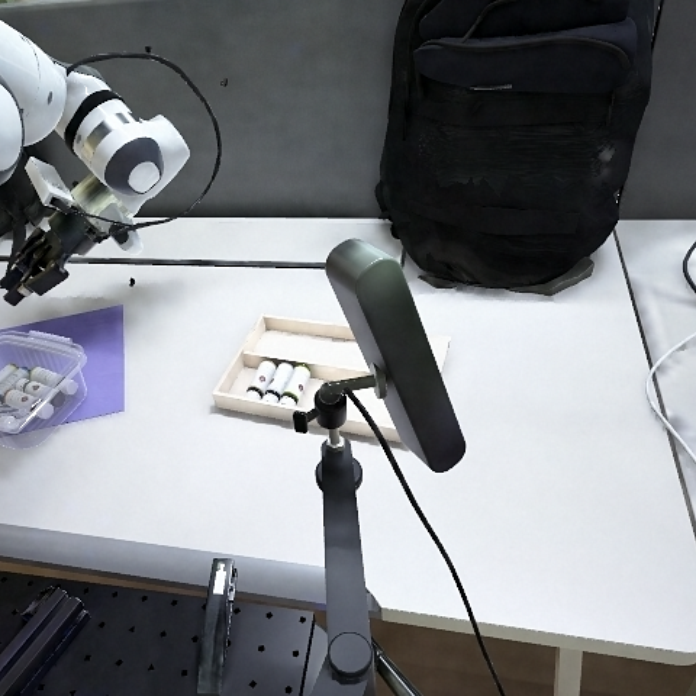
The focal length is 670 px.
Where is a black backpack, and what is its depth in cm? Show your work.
Location: (496, 106)
Edges: (385, 133), (633, 150)
Span in the image = √((633 − 385)² + (150 − 133)²) = 249 px
Physical span ≈ 35.8 cm
Distance = focal length × physical span / span in the image = 670 × 35.8 / 249 = 96.3 cm
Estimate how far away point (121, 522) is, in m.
0.779
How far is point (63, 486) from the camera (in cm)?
83.3
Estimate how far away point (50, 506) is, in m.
0.810
